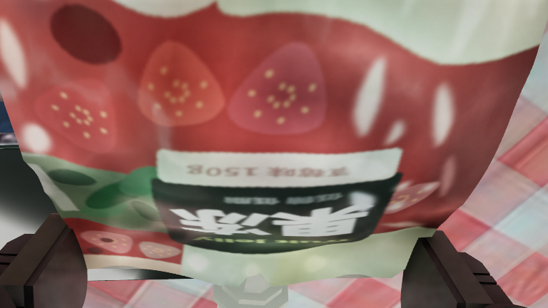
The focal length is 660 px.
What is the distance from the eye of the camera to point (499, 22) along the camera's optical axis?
98 millimetres

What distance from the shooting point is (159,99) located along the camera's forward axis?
93mm

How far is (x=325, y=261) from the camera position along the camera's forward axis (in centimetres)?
14.8

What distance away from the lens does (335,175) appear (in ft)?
0.346

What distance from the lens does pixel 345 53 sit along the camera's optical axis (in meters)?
0.091

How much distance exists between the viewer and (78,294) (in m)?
0.144

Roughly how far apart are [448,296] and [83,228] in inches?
2.92

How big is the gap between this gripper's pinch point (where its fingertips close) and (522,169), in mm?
187

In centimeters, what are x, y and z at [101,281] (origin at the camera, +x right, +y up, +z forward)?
(-8.9, -6.6, 33.9)

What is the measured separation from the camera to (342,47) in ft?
0.298

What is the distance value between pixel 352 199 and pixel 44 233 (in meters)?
0.063

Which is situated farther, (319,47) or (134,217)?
(134,217)

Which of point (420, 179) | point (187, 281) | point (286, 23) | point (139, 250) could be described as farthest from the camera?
point (187, 281)

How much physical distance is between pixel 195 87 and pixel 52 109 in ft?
0.081

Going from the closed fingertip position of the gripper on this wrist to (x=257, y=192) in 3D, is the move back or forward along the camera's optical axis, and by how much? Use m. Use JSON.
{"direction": "back", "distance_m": 0.045}

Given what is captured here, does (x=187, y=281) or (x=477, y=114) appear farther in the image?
(x=187, y=281)

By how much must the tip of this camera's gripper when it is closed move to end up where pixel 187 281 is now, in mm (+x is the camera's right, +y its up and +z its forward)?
(-39, -42, 186)

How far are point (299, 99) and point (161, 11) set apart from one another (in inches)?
0.90

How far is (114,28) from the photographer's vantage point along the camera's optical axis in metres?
0.089

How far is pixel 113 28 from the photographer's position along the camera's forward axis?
0.293ft

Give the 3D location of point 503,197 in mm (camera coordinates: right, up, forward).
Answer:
(108, -21, 307)

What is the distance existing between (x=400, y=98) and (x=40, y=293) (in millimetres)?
71

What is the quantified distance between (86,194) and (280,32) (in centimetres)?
5.1

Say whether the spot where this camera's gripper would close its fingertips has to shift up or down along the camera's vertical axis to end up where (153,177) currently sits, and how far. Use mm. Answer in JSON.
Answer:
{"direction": "up", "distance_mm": 20}

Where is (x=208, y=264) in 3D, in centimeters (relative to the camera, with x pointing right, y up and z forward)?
(-1.5, -2.5, 14.6)

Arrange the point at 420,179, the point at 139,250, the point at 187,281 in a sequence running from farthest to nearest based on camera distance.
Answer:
1. the point at 187,281
2. the point at 139,250
3. the point at 420,179

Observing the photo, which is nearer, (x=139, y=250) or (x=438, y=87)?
(x=438, y=87)
